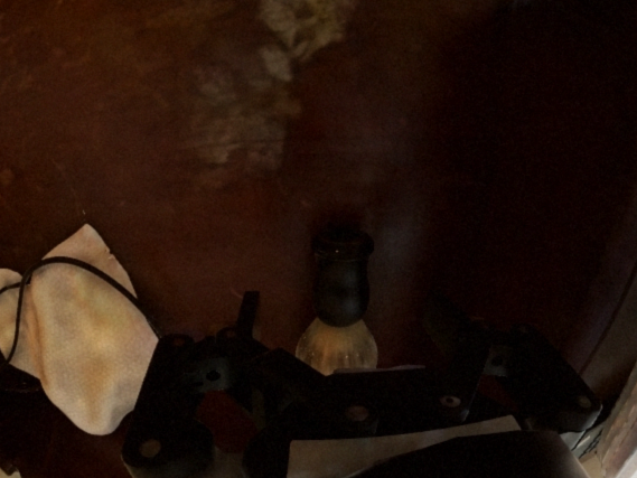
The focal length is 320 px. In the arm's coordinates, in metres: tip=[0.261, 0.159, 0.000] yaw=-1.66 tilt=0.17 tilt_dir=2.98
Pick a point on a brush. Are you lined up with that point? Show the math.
Brush: pixel (330, 302)
Going straight down, the gripper lands at: (341, 293)
Gap right in the picture: about -0.005 m
Gap up in the picture: about -0.007 m
Picture right, in the arm's axes = (cos(yaw), sin(yaw)) = (cos(-1.66), sin(-1.66)) = (-0.089, -0.996)
Picture up, in the arm's axes = (-sin(yaw), cos(yaw)) = (0.996, -0.089)
Move = gap right * picture right + gap up * picture up = -0.005 * (-0.089, -0.996) + (-0.007) * (0.996, -0.089) = (-0.007, 0.006) m
Goal = tip + move = (0.261, 0.159) + (-0.007, 0.006) = (0.254, 0.165) m
Distance to move = sqrt((-0.007)^2 + 0.006^2) = 0.009 m
Lined up (within 0.02 m)? 0.009 < 0.02, so yes
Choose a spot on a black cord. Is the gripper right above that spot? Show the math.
Black cord: pixel (142, 309)
Going straight down, the gripper lands at: (341, 293)
Gap right in the picture: about -0.127 m
Gap up in the picture: about -0.024 m
Picture right, in the arm's axes = (cos(yaw), sin(yaw)) = (cos(-1.66), sin(-1.66)) = (-0.089, -0.996)
Picture up, in the arm's axes = (-sin(yaw), cos(yaw)) = (0.996, -0.089)
Move = gap right * picture right + gap up * picture up = -0.127 * (-0.089, -0.996) + (-0.024) * (0.996, -0.089) = (-0.013, 0.129) m
Goal = tip + move = (0.261, 0.159) + (-0.013, 0.129) = (0.248, 0.288) m
Distance to move = sqrt((-0.013)^2 + 0.129^2) = 0.130 m
Lined up (within 0.02 m)? 0.130 >= 0.02, so no
